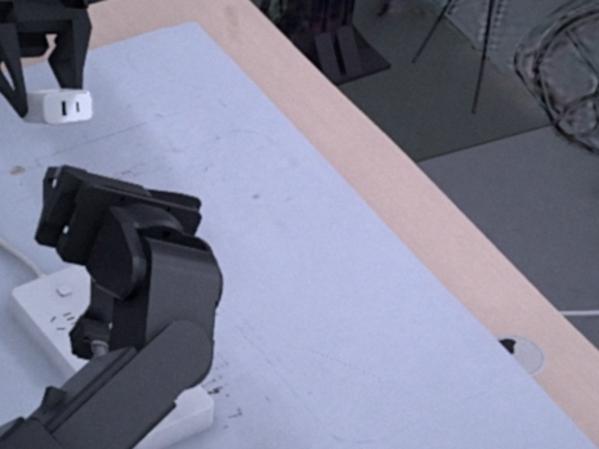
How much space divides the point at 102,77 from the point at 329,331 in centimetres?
42.3

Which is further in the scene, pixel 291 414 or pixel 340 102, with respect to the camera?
pixel 340 102

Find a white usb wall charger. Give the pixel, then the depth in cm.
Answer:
[40,102], 187.2 cm

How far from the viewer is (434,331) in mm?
2037

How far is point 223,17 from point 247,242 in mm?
384

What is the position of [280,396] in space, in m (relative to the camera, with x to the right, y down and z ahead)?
(-0.017, 0.154, 1.954)

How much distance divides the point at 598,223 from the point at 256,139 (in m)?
1.03

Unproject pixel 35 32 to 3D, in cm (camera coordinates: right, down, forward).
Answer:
(-23.7, -17.2, 196.1)

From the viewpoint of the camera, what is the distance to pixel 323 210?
7.054ft

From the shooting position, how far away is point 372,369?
6.533ft

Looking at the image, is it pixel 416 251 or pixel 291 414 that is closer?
pixel 291 414

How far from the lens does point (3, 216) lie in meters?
2.10

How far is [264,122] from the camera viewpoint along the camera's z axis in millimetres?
2243

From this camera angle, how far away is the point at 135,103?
2.25 metres

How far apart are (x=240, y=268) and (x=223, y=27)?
1.318 feet

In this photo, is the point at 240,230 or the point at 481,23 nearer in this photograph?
the point at 240,230

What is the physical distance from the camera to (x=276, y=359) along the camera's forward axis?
198.9 centimetres

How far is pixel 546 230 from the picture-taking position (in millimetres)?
3113
